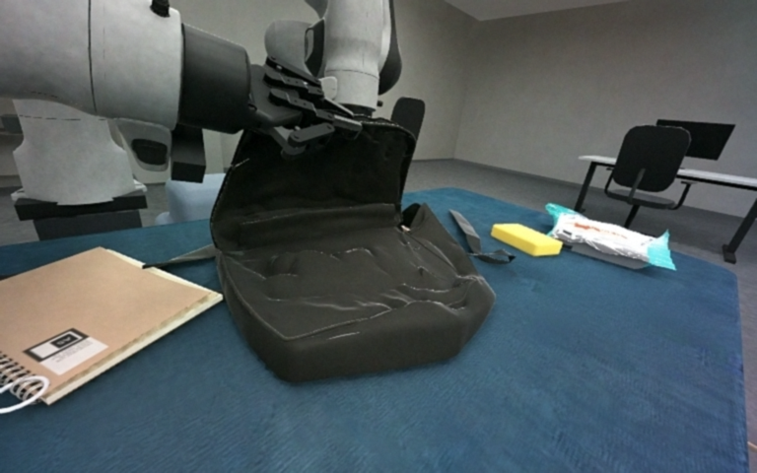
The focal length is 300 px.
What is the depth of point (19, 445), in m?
0.19
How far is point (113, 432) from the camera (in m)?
0.21
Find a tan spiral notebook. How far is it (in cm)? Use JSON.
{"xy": [110, 314], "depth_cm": 29.1}
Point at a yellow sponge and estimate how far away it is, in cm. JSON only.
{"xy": [525, 236], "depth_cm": 57.9}
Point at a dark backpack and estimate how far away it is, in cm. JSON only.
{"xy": [308, 289], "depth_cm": 33.2}
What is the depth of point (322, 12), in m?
0.72
